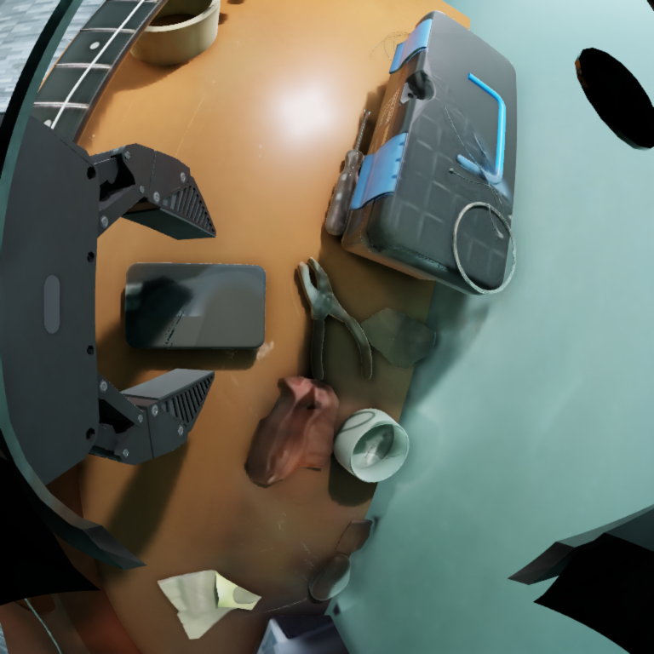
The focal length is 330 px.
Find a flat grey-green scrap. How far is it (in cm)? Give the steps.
Position in the image: (387, 324)
Opposite edges: (384, 356), (408, 315)
Span in the image = √((408 − 384)² + (356 − 315)²) = 48 px
True span ≈ 4.3 cm
Distance = focal length × true span / span in the image = 330 × 4.3 / 48 = 29.6 cm
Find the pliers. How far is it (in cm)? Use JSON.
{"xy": [321, 305], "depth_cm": 25.9}
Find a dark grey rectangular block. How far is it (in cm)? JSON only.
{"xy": [215, 294], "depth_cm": 22.4}
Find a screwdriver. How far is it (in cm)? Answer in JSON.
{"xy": [346, 184], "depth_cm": 25.1}
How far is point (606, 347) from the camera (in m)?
0.137
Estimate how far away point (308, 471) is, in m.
0.274
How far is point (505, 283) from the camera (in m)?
0.205
